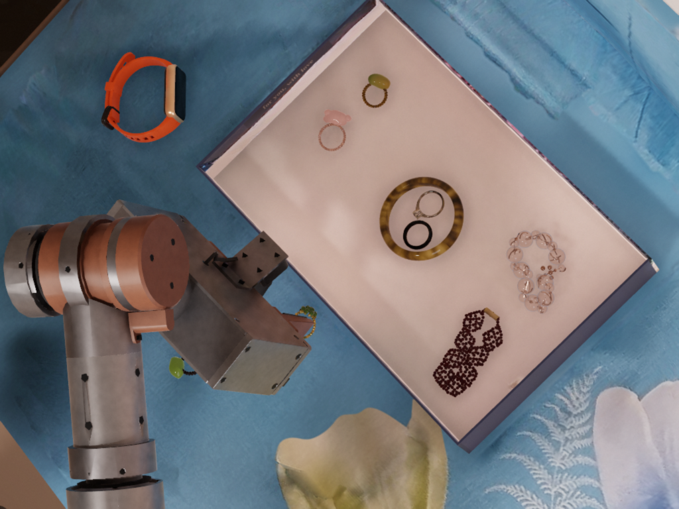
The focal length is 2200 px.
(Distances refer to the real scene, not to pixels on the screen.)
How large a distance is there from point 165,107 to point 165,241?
416mm

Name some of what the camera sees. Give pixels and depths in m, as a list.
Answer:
- clear bead bracelet [536, 300]: 1.565 m
- mottled brown bangle [400, 192]: 1.625 m
- pink ring [339, 120]: 1.656 m
- orange smart watch [175, 97]: 1.693 m
- dark red beaded bracelet [443, 386]: 1.578 m

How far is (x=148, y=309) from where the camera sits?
1.29 m

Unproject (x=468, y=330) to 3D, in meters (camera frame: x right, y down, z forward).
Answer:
(0.093, 0.055, 1.584)

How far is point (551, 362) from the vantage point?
1543 mm

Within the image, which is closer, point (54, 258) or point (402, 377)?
point (54, 258)

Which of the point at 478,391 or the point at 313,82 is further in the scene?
the point at 313,82

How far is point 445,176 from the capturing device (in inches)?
64.06

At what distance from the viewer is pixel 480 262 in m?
1.60

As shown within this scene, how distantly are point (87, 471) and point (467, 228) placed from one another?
1.398 feet

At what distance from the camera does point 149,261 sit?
4.182 feet

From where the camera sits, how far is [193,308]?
4.727 feet

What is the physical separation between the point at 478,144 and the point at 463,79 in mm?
51

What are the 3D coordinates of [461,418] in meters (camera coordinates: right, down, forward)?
(0.087, 0.117, 1.572)

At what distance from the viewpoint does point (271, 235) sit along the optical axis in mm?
1659

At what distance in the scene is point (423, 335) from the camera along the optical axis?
5.244 ft

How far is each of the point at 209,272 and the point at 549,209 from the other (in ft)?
0.88

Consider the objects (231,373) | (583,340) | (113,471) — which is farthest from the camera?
(583,340)
